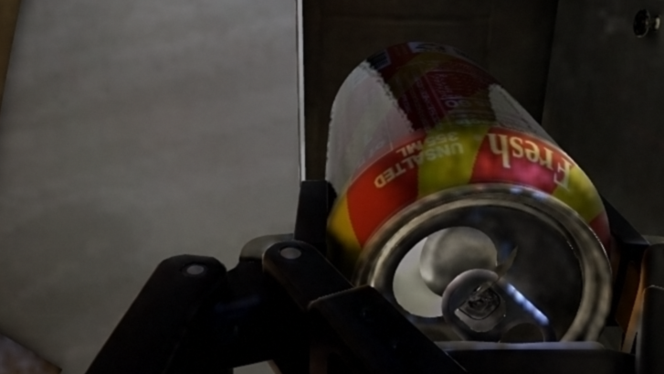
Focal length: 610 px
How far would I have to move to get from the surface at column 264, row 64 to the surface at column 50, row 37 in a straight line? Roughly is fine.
13 centimetres

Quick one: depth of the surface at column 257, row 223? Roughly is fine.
42 centimetres

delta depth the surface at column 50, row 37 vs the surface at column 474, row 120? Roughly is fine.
24 centimetres

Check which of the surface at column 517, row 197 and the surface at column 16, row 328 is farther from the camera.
the surface at column 16, row 328

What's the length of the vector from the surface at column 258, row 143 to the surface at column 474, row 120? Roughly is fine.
28 centimetres

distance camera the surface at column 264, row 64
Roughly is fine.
38 centimetres

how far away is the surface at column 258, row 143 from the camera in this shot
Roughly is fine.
40 centimetres

